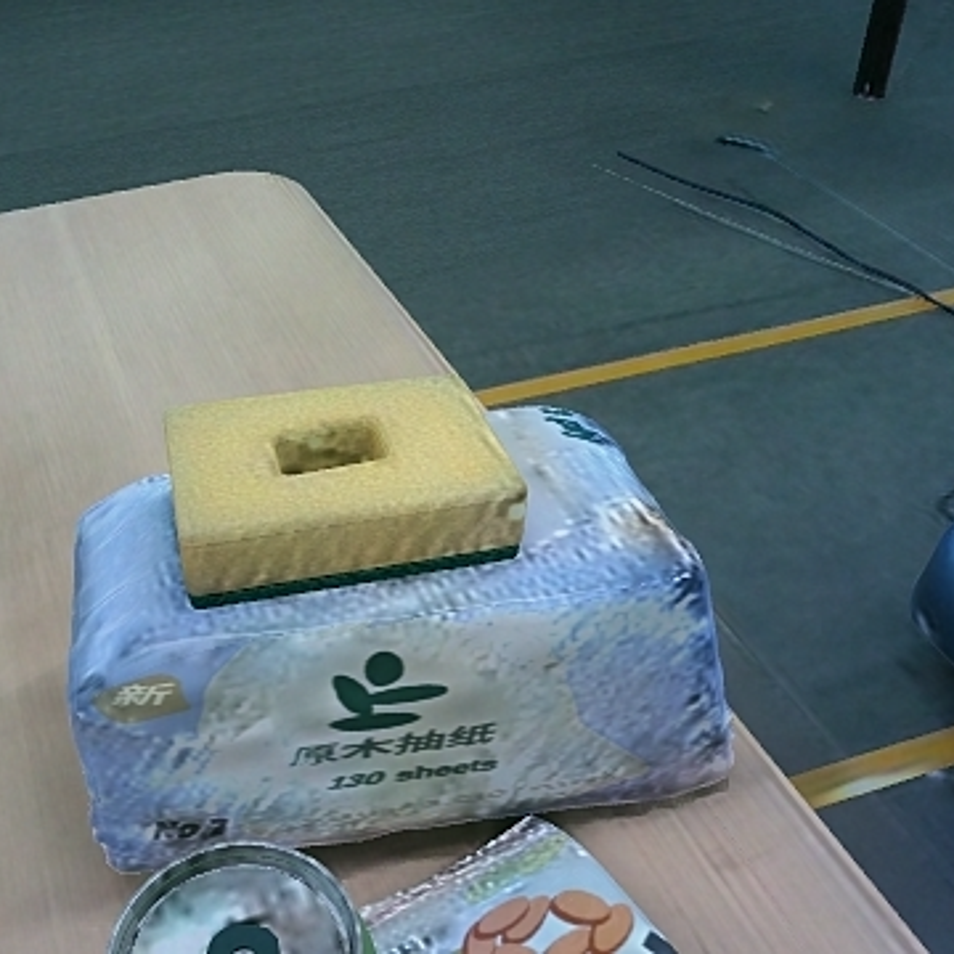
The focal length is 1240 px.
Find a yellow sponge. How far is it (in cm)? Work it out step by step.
Location: (356, 470)
Edges: (175, 509), (513, 464)
Apparent size = sqrt((513 - 175)**2 + (509 - 464)**2) = 341 px
True size ~ 10.6 cm
Distance from the camera = focal length * true size / apparent size = 1240 * 10.6 / 341 = 38.5 cm
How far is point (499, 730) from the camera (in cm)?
41.3
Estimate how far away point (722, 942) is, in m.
0.413
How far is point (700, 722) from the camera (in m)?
0.433
